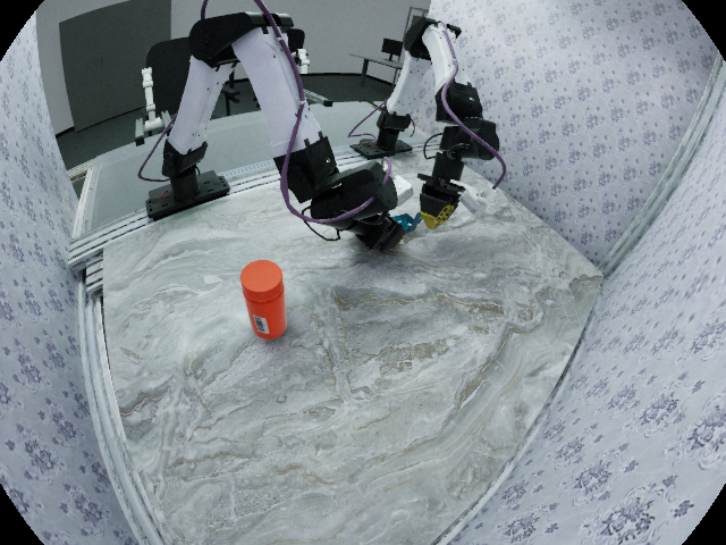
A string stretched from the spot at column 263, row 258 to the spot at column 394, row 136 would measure 22 inches.
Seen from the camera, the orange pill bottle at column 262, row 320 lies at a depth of 14 inches.
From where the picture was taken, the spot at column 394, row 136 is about 32 inches away.
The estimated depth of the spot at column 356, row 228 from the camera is 18 inches.
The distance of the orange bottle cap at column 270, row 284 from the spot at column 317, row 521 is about 11 inches.
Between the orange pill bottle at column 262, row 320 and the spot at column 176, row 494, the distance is 10 inches.
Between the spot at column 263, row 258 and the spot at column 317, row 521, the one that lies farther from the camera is the spot at column 263, row 258.
